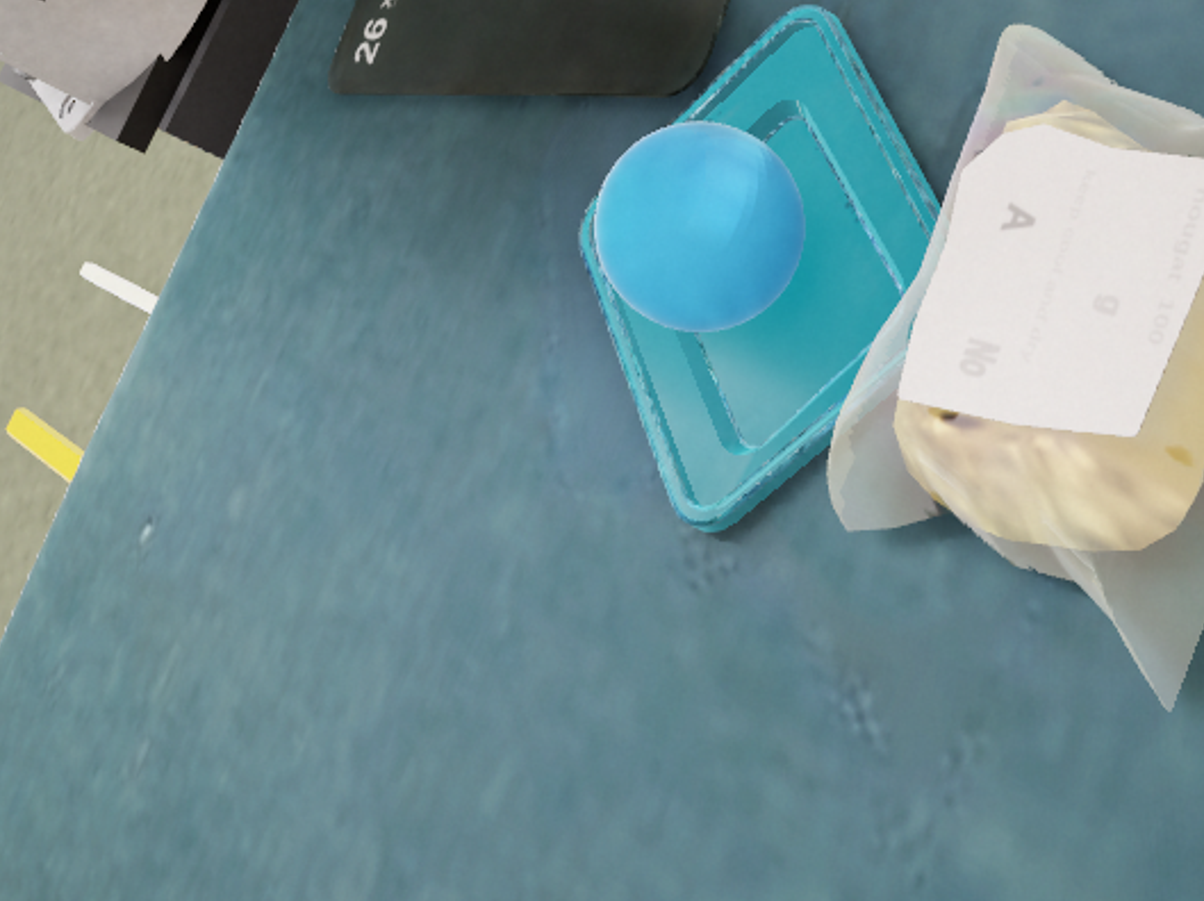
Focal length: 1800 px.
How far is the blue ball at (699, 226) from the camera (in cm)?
52.6
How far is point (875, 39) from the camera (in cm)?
56.7
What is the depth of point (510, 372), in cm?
63.4
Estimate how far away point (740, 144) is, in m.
0.521
